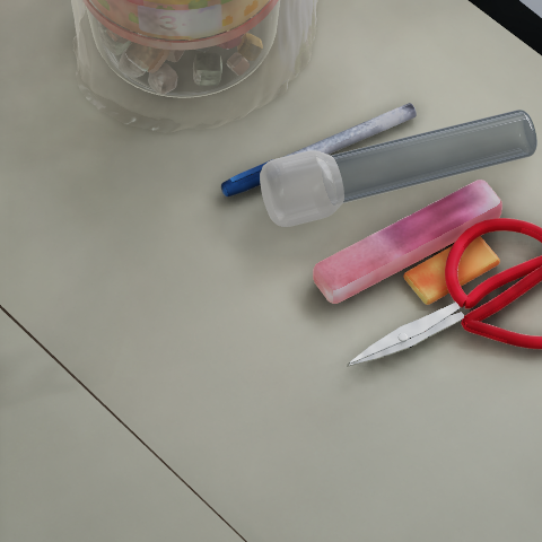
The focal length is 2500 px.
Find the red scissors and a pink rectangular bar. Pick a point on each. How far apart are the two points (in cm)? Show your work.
Red scissors: at (536, 265), depth: about 163.7 cm
Pink rectangular bar: at (445, 217), depth: about 164.4 cm
Difference in the image plane: about 6.8 cm
Depth difference = 164.4 - 163.7 = 0.7 cm
Straight-line distance = sqrt(difference in the image plane^2 + depth difference^2) = sqrt(6.8^2 + 0.7^2) = 6.8 cm
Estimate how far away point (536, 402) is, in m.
1.594
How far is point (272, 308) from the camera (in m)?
1.624
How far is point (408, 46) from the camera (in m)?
1.746
